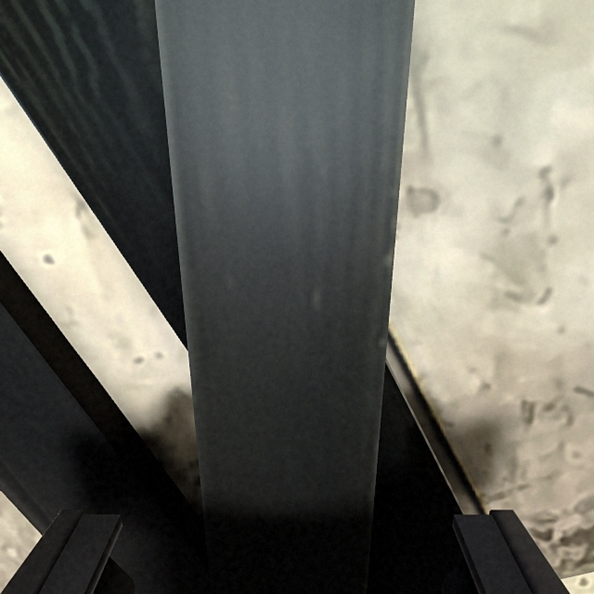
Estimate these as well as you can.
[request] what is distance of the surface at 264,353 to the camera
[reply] 0.105 m
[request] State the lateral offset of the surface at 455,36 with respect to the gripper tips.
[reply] 0.047 m to the right
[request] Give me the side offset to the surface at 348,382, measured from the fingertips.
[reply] 0.015 m to the right
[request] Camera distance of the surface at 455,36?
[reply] 0.124 m
